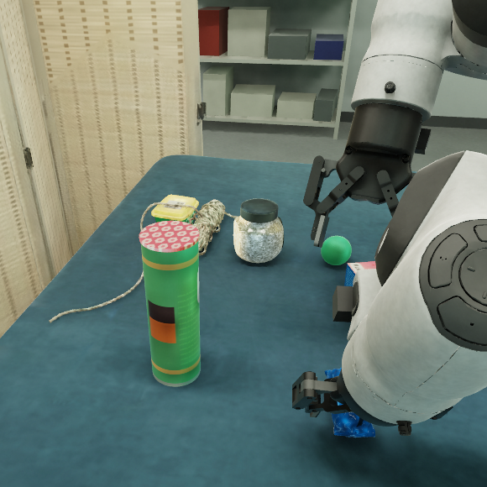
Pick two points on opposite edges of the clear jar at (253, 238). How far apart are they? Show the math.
True size: about 9.1 cm
Opposite edges: (233, 238), (283, 238)
Size in pixels = 283 - 233 = 50 px
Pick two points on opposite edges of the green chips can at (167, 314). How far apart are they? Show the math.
True size: about 6.3 cm
Opposite edges: (147, 316), (199, 313)
Size in pixels = sqrt((199 - 147)^2 + (316 - 313)^2) = 52 px
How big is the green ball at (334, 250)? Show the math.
True size: about 5.1 cm
Opposite edges: (320, 250), (351, 250)
Size in pixels = 351 - 320 = 31 px
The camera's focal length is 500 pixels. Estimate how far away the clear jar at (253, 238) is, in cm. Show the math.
Depth = focal length * true size / size in pixels = 500 * 9.1 / 50 = 91.0 cm
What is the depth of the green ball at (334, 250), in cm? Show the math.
Depth = focal length * true size / size in pixels = 500 * 5.1 / 31 = 82.3 cm
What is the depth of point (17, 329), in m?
0.745
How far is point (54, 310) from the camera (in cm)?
78.3
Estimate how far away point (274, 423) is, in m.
0.588
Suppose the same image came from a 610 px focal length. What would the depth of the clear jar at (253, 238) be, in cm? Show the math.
Depth = focal length * true size / size in pixels = 610 * 9.1 / 50 = 111.0 cm
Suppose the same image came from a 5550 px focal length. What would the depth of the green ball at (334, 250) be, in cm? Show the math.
Depth = focal length * true size / size in pixels = 5550 * 5.1 / 31 = 913.1 cm
